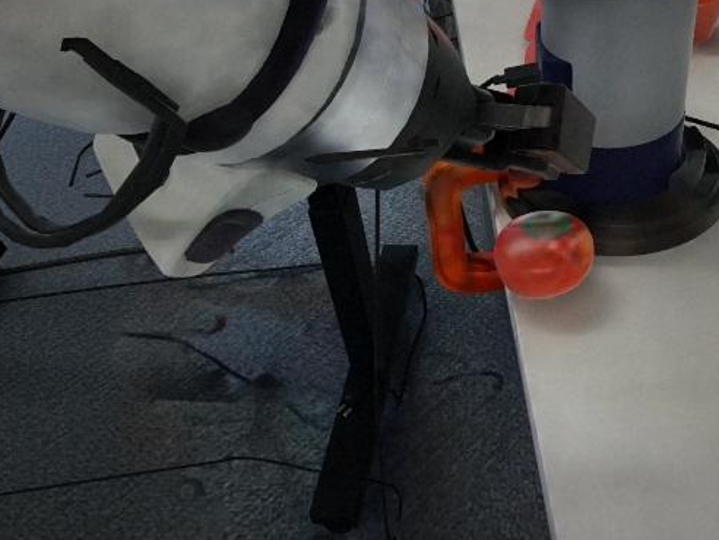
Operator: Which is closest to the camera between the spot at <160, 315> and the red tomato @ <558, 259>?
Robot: red tomato @ <558, 259>
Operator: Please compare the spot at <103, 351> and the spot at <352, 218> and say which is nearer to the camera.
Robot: spot at <352, 218>
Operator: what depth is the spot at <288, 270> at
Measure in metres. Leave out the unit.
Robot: 1.67
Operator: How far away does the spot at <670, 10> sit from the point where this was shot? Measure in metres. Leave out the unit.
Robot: 0.43
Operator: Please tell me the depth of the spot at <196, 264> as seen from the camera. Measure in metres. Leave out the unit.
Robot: 0.28
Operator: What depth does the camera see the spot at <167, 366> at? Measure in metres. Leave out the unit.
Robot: 1.53
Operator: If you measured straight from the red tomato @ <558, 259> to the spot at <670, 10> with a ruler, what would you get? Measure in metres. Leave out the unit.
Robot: 0.15
